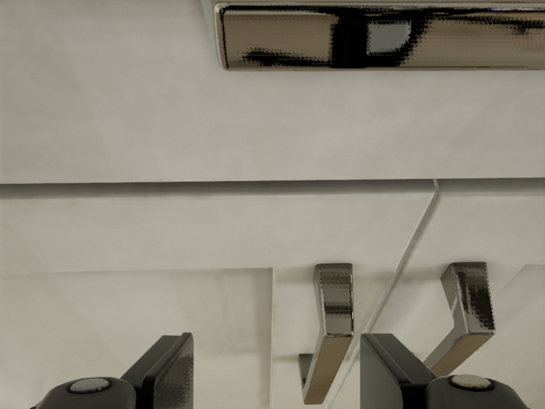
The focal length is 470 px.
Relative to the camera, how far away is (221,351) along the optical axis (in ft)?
1.087

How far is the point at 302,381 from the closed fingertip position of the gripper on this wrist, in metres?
0.215

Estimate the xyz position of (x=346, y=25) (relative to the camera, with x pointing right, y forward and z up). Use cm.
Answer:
(1.1, 7.1, 2.7)

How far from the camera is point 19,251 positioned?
19.1 centimetres

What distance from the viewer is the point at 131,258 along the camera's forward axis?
0.199 meters

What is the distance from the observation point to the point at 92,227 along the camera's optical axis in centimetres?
17.8

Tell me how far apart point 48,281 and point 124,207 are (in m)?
0.093

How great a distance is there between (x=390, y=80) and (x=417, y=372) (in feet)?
0.241

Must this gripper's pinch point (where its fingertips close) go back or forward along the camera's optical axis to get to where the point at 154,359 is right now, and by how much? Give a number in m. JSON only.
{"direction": "back", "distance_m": 0.022}

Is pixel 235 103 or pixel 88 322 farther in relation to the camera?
pixel 88 322

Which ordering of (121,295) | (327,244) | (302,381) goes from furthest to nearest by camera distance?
(302,381) → (121,295) → (327,244)

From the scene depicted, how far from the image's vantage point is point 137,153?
142 mm

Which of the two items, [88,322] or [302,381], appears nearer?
[88,322]

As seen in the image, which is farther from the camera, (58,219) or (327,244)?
(327,244)

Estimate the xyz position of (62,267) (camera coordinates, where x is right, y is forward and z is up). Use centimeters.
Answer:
(-9.1, 20.4, -2.7)

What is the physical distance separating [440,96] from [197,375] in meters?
0.325

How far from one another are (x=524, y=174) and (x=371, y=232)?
0.058 metres

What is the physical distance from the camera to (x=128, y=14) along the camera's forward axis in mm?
103

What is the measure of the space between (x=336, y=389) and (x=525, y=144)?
336mm

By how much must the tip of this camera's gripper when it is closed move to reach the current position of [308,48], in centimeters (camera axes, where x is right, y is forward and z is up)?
(0.5, -3.4, 6.5)

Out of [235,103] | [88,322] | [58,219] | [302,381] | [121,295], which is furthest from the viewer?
[302,381]

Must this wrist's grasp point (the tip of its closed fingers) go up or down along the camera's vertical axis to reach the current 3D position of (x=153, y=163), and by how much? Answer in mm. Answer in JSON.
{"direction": "up", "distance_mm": 53}

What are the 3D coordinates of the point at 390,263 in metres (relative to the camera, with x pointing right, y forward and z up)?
(0.053, 0.210, -0.026)

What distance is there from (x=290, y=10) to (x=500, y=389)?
0.060 metres

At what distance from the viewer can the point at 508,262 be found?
0.694 feet

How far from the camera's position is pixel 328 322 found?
0.198 m

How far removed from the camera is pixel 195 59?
114 mm
